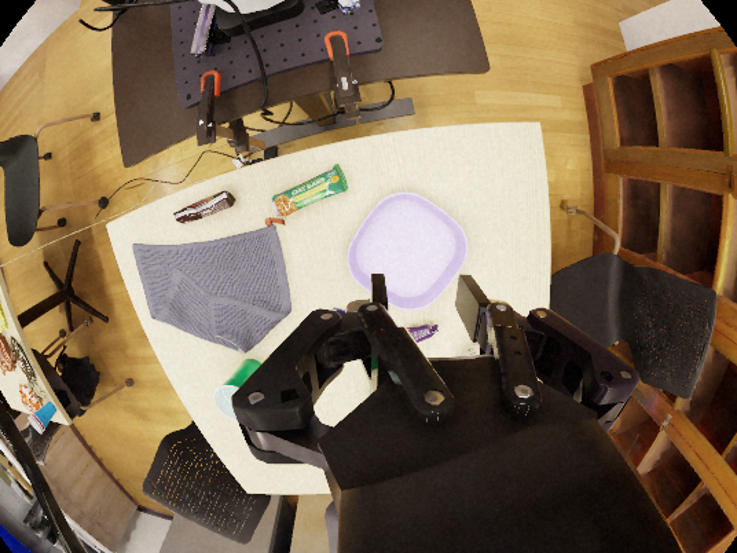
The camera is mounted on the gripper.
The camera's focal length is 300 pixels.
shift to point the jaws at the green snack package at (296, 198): Left by 14.4 cm and up by 0.5 cm
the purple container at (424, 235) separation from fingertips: 35.7 cm
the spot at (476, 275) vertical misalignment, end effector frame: Down by 13.7 cm
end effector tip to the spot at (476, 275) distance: 41.0 cm
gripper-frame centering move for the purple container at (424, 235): Right by 6.7 cm and down by 6.4 cm
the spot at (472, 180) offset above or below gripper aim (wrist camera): Up by 3.5 cm
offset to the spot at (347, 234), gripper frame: Left by 6.5 cm, down by 6.3 cm and forward by 34.8 cm
